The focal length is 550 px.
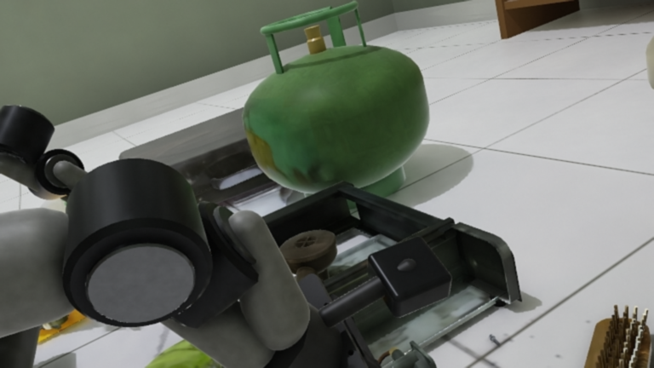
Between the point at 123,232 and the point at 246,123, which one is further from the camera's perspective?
the point at 246,123

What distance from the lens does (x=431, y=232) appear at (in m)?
0.583

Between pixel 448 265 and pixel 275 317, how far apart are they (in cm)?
33.6

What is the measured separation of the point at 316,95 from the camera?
789 mm

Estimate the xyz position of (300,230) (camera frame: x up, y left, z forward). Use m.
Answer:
(-0.068, 0.039, 0.806)

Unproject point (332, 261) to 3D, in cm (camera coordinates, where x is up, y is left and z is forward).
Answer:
(-8.9, -0.6, 64.3)

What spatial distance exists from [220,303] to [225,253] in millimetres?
33

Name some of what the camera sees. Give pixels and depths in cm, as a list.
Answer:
- wooden wire brush (630, 350): 44.0 cm
- green gas cylinder (343, 116): 78.1 cm

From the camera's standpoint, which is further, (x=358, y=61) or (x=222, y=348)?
(x=358, y=61)

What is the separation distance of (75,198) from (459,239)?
0.431 metres

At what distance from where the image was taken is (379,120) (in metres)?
0.795

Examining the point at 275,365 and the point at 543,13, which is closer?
the point at 275,365

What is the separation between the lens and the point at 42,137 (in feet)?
2.200

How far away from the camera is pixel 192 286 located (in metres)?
0.253

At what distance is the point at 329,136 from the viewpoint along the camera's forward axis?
2.591 ft

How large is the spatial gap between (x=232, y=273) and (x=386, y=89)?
0.550 meters

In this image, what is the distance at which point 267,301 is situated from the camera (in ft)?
1.024

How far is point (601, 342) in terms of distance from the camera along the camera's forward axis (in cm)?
45.7
